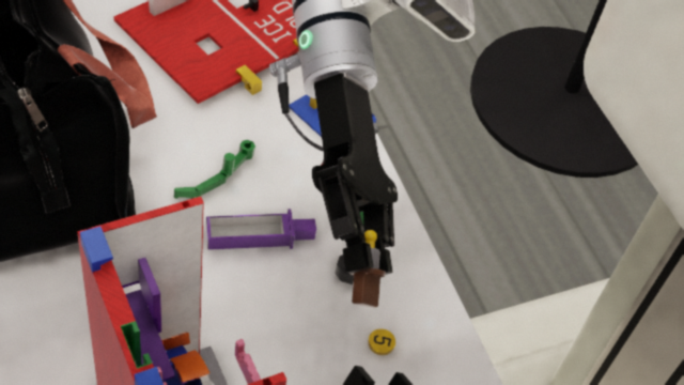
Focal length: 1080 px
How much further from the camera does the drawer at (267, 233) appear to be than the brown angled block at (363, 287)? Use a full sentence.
The distance from the camera to the drawer at (267, 233) exceeds that to the brown angled block at (363, 287) by 227 mm.
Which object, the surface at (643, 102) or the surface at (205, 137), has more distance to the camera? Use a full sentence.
Comparing how far the surface at (643, 102) and the surface at (205, 137) are from the camera, the farther is the surface at (205, 137).
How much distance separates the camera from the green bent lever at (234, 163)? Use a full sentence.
The camera's distance to the green bent lever at (234, 163) comes out to 1037 mm.
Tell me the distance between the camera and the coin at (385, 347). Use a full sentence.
The distance from the camera to the coin at (385, 347) is 938 mm.
